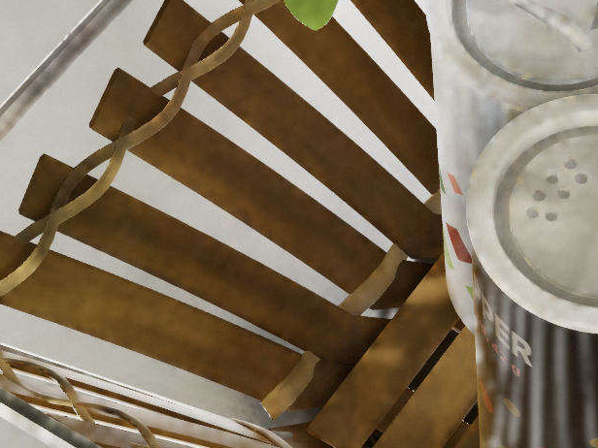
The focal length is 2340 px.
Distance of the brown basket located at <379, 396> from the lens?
0.445 m
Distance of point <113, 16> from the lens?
0.384 m
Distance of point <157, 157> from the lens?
0.400 m
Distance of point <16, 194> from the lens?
0.485 m
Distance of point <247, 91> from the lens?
0.414 m
